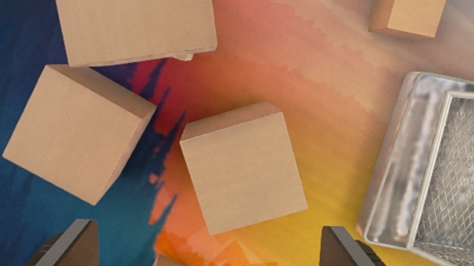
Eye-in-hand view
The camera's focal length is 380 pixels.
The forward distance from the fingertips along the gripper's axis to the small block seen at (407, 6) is 0.10 metres.
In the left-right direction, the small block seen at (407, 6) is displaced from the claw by 0.12 metres right.
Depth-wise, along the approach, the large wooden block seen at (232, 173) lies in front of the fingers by 0.07 metres.
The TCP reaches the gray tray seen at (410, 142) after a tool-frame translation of 0.13 metres right, 0.02 metres up and 0.11 metres forward.
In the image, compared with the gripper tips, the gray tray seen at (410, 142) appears higher.
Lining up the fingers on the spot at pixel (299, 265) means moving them 0.07 metres right and 0.08 metres down.
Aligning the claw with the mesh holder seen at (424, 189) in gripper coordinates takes 0.14 metres right and 0.01 metres down.
